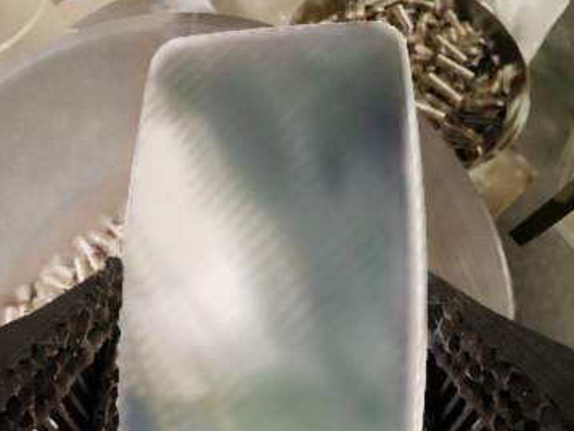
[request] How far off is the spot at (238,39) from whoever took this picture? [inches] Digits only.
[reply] 3.9
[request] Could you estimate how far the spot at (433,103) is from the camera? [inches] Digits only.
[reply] 10.3
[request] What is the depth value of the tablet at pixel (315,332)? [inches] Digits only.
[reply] 3.2
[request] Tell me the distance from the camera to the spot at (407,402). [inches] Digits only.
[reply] 2.9
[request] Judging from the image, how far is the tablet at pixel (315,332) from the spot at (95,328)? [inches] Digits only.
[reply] 1.8
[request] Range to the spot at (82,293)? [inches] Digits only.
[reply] 2.9
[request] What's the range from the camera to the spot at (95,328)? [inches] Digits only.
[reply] 3.0
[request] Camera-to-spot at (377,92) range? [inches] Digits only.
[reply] 3.5
